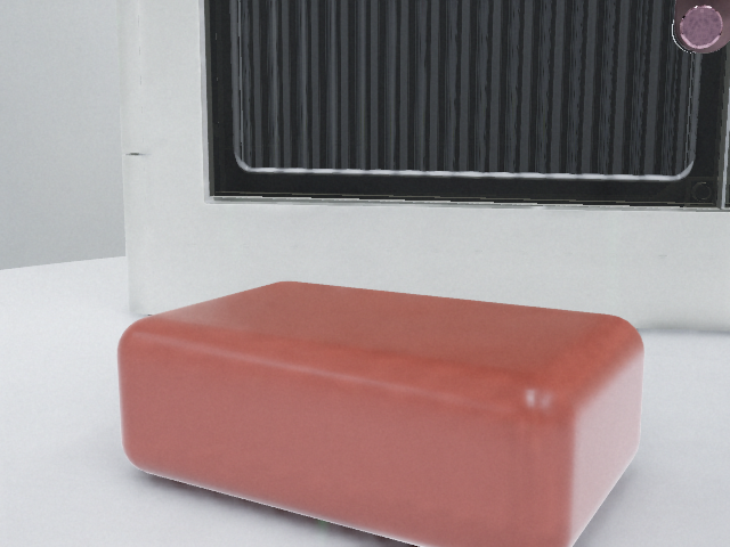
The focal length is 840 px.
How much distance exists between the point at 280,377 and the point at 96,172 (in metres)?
0.56

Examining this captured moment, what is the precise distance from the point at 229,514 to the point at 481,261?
0.18 meters

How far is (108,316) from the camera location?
34.5 cm

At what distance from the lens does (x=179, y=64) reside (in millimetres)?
327

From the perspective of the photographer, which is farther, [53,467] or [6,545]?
[53,467]

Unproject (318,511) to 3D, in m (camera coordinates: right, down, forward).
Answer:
(-0.009, 0.044, 0.157)

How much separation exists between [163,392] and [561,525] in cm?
8.2

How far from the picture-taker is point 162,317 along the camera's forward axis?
0.18 meters

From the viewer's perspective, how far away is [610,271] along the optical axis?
12.46 inches

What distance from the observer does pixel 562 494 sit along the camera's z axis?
136 mm

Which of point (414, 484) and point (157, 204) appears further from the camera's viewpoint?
point (157, 204)

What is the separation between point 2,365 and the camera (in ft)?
0.90

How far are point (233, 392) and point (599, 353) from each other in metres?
0.07

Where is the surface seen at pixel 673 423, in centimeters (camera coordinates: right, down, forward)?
(8.0, 3.9, 21.8)

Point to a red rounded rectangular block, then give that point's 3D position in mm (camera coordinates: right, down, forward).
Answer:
(477,389), at (18, 19, 138)

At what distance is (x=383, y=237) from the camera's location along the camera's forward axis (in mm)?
327

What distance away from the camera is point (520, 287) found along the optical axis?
0.32 m

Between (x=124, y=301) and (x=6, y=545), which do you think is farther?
(x=124, y=301)
